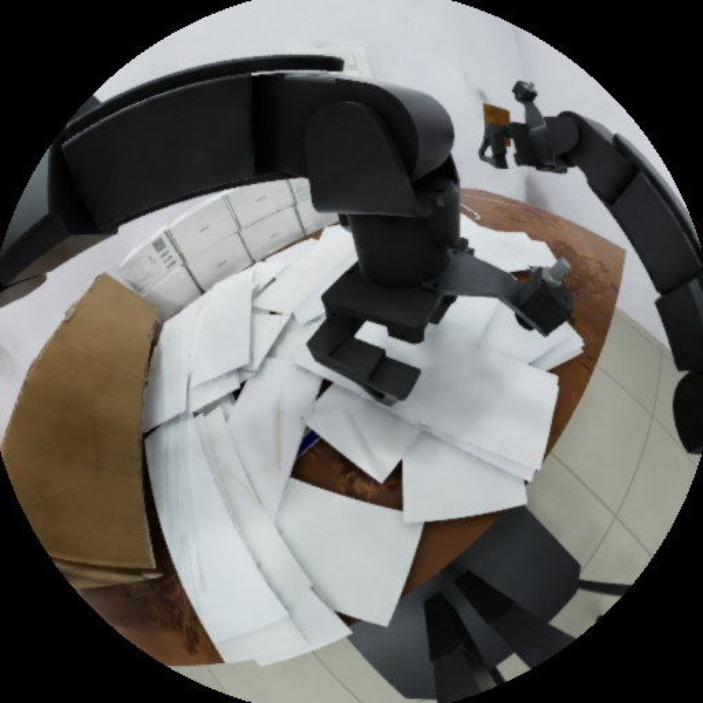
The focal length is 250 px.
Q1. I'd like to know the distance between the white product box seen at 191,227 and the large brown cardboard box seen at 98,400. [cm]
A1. 38.2 cm

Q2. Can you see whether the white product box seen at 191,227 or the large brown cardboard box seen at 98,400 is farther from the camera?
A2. the white product box

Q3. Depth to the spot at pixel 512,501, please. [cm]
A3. 13.7 cm

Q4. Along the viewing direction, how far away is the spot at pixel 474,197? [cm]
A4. 54.9 cm

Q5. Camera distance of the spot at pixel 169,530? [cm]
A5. 16.4 cm

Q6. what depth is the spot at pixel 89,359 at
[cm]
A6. 18.7 cm

